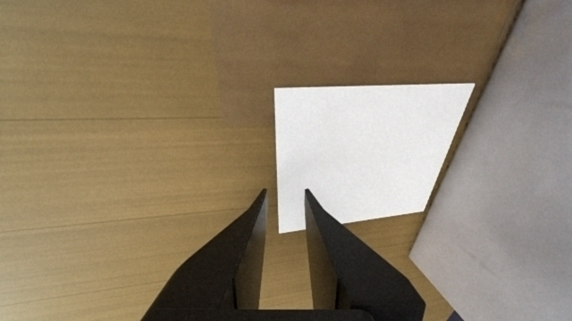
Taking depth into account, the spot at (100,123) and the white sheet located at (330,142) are 5.2 inches apart.
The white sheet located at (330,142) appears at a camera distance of 5.1 inches.
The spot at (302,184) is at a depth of 5.5 inches.
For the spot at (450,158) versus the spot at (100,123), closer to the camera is the spot at (100,123).
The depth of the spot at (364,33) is 4.1 inches.
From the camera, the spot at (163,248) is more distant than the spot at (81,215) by 0.9 inches.
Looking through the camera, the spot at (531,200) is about 4.5 inches away.
